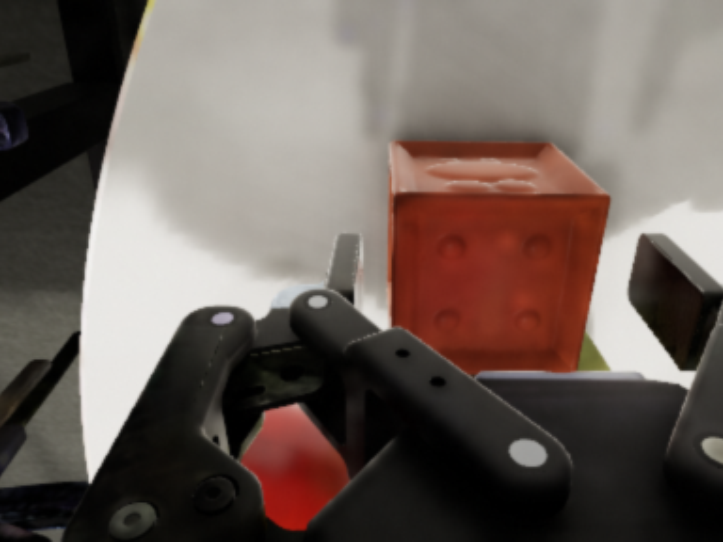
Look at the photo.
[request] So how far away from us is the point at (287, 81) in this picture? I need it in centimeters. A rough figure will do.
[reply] 18 cm
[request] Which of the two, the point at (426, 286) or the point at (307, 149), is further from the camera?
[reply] the point at (307, 149)
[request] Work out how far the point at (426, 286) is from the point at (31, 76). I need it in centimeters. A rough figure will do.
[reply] 95 cm
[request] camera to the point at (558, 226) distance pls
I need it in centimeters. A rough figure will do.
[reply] 14 cm
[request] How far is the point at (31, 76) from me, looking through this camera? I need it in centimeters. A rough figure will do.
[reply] 89 cm
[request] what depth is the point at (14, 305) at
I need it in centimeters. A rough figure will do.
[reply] 108 cm
